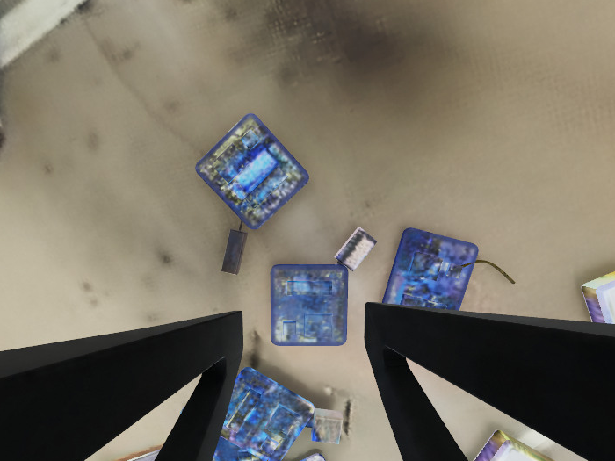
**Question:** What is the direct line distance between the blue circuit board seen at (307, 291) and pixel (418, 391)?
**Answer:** 4.1 centimetres

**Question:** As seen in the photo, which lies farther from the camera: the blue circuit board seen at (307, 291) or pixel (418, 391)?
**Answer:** the blue circuit board seen at (307, 291)

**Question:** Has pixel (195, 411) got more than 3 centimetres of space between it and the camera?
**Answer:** yes

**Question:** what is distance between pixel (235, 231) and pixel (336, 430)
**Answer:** 8.4 centimetres

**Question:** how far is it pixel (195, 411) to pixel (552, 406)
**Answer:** 5.7 centimetres

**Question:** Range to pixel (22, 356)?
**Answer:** 1.7 centimetres

